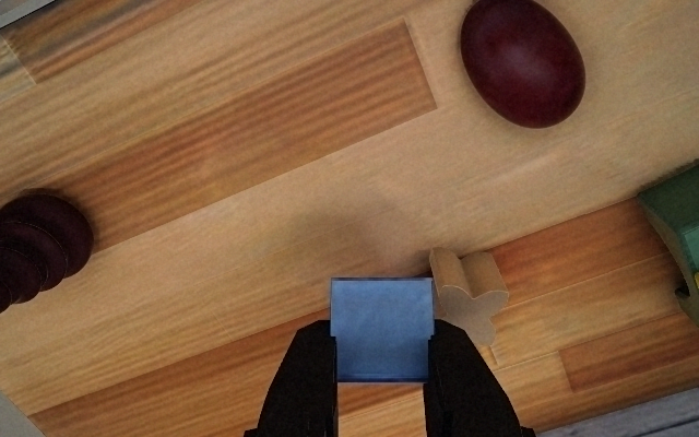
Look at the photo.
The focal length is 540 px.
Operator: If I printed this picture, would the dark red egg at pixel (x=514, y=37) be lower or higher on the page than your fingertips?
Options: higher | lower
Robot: higher
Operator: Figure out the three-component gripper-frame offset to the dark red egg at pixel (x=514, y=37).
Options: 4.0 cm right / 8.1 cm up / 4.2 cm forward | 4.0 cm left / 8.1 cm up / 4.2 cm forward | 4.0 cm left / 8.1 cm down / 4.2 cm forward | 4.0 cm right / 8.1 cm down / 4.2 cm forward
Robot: 4.0 cm right / 8.1 cm up / 4.2 cm forward
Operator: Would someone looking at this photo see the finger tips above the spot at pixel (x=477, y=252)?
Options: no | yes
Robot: no
